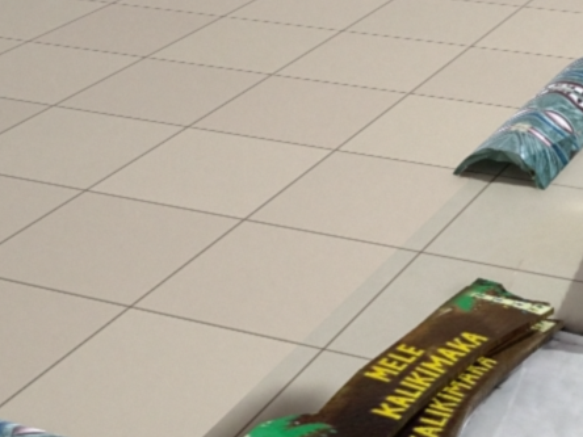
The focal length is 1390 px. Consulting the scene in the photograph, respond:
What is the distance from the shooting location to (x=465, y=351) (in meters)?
1.682

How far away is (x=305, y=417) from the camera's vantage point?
5.104ft

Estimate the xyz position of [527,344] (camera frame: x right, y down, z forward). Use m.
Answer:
(0.300, 0.161, 1.750)

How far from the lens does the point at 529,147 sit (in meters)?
2.242

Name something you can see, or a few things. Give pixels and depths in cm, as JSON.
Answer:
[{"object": "dark brown lettered sign", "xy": [449, 336], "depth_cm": 171.7}]

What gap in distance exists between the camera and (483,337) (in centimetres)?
171.0

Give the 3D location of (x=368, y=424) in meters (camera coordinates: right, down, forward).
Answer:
(0.085, 0.229, 1.535)

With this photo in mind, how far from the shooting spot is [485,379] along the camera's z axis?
1663 millimetres

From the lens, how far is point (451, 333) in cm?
172.3

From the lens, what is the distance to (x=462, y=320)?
1754mm

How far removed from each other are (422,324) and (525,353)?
0.136 m

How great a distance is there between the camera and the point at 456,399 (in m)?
1.621
